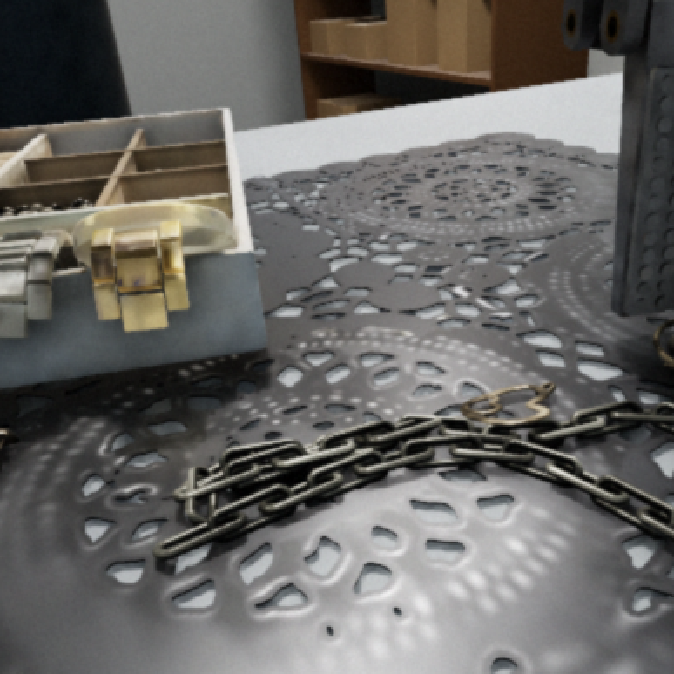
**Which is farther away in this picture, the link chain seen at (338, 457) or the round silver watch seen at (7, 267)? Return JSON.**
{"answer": "round silver watch"}

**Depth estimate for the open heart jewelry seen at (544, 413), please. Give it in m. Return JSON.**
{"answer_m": 0.137}

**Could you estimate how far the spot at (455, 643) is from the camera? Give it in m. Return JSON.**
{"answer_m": 0.097}

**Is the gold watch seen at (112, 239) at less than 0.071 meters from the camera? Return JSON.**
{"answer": false}

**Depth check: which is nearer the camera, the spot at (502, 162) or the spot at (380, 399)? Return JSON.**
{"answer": "spot at (380, 399)"}

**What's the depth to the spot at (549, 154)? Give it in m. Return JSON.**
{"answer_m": 0.352}

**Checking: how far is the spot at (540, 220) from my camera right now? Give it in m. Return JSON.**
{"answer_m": 0.260}

